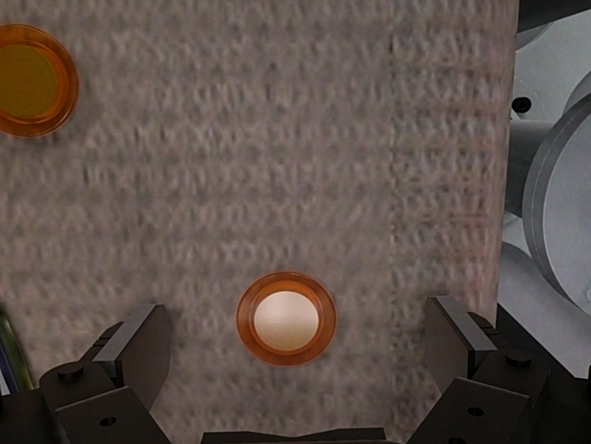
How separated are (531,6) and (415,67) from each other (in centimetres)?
41.4

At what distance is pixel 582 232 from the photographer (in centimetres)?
37.8

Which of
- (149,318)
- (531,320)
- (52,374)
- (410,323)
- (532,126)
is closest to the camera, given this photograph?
(52,374)

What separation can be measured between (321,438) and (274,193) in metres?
0.078

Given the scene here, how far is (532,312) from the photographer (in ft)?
3.039

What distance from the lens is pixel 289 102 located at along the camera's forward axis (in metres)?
0.144

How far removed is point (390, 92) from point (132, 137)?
0.075 m

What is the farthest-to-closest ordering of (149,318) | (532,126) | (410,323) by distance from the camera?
(532,126) → (410,323) → (149,318)

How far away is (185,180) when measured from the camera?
0.487ft

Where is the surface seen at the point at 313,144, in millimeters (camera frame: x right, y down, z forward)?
(5, -22, 146)

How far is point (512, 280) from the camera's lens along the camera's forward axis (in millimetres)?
913

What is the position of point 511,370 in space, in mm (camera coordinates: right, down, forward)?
(43, 29, 102)

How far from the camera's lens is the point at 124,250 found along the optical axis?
15.3cm

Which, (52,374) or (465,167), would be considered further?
(465,167)

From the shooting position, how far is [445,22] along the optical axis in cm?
13.9

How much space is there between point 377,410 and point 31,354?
0.111m

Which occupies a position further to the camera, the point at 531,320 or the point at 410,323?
the point at 531,320

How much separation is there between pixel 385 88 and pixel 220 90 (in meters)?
0.046

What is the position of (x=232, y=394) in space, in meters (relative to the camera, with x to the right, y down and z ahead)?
(-0.020, 0.055, 0.164)

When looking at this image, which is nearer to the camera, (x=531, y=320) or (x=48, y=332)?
(x=48, y=332)

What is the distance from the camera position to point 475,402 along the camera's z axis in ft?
0.270

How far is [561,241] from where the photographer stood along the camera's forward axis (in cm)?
38.0

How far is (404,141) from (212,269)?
2.69 inches
